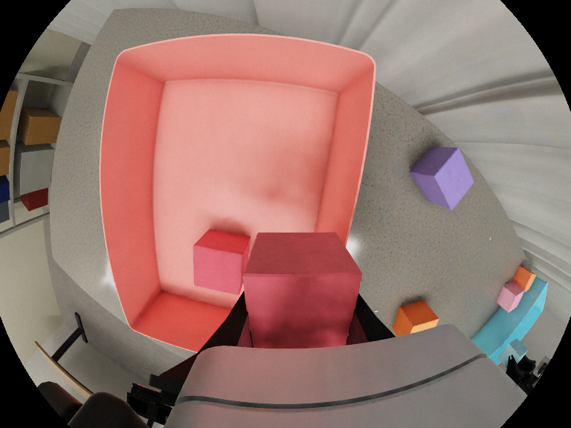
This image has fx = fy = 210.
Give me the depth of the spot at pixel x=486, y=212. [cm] About 26.3 centimetres
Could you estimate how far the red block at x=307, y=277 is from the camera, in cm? About 8.9 centimetres
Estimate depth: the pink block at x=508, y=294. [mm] About 292 millimetres
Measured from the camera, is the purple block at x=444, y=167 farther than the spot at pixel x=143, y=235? No
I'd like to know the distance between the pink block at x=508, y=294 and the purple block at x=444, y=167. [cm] About 49.3 centimetres
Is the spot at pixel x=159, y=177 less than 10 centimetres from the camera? No
